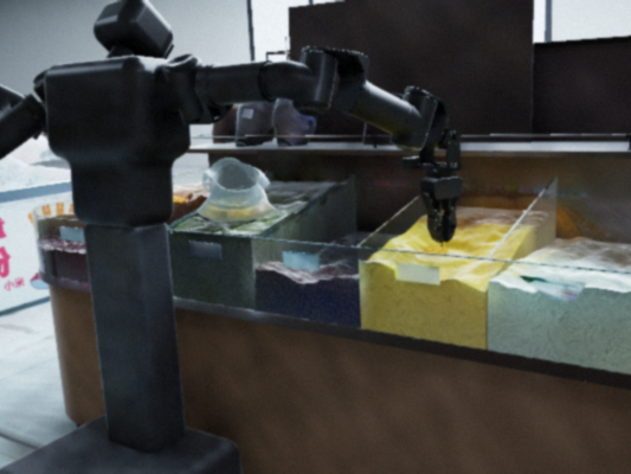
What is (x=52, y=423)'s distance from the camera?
2.500m

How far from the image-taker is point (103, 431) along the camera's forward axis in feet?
6.188

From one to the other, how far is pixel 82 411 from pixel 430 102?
1.545 meters

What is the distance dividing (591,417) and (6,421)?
2034 mm

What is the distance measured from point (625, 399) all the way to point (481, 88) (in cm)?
97.7

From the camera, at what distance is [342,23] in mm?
2186

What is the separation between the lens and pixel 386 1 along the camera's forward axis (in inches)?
82.48

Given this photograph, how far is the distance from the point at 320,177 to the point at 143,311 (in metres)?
0.760

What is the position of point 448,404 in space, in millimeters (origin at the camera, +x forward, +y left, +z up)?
(1556, -290, -367)

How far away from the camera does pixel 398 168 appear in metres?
2.053

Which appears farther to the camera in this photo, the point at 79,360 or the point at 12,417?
the point at 12,417

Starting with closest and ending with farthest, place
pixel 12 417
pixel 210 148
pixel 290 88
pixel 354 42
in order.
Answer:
1. pixel 290 88
2. pixel 354 42
3. pixel 210 148
4. pixel 12 417

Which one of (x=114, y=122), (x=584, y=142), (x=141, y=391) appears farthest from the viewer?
(x=584, y=142)

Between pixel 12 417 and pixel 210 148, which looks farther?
pixel 12 417

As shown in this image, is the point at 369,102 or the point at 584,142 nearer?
the point at 369,102

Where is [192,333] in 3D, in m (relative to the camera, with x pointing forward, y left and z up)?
(1.956, 0.341, -0.267)

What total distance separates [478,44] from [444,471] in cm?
113.4

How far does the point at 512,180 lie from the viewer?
1879 millimetres

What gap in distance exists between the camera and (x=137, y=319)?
66.49 inches

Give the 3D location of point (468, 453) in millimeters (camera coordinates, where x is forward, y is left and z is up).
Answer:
(1553, -334, -472)

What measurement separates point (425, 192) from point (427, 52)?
1.965 feet

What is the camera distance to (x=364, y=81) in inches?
56.29

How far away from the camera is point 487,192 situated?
192.2cm
